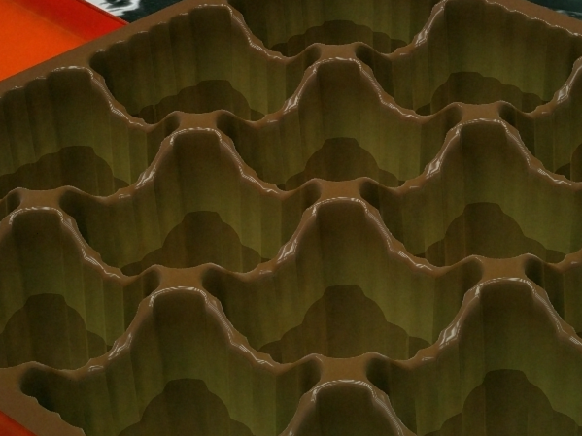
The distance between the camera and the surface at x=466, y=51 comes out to 0.47 m.
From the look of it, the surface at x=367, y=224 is 0.39 m from the camera.
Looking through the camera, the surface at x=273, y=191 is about 0.41 m away.
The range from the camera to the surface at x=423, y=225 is 0.41 m.
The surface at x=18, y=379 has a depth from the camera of 0.34 m.
